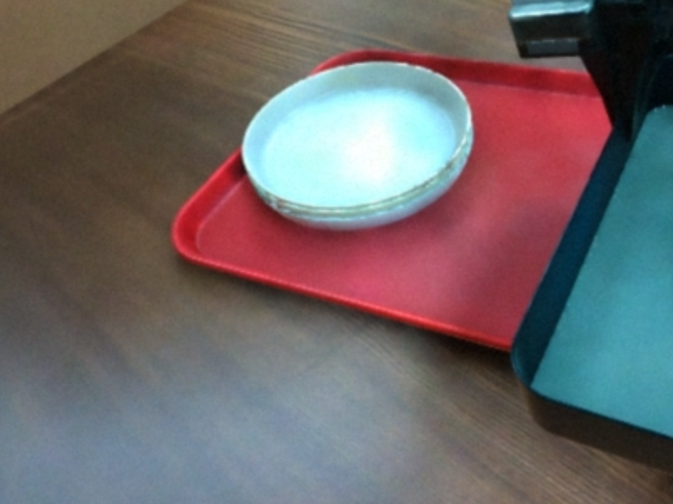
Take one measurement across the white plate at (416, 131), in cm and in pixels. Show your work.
True size ≈ 18.5 cm
Edges: (245, 164), (469, 108)
Size in pixels = √((469 - 245)² + (164 - 108)²) = 231 px
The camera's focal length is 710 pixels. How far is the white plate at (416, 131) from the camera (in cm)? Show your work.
Depth = focal length · true size / size in pixels = 710 · 18.5 / 231 = 56.9 cm
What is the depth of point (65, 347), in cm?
49.7
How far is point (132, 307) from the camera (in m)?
0.517
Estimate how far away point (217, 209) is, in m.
0.580
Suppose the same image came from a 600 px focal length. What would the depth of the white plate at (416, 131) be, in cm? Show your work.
Depth = focal length · true size / size in pixels = 600 · 18.5 / 231 = 48.1 cm
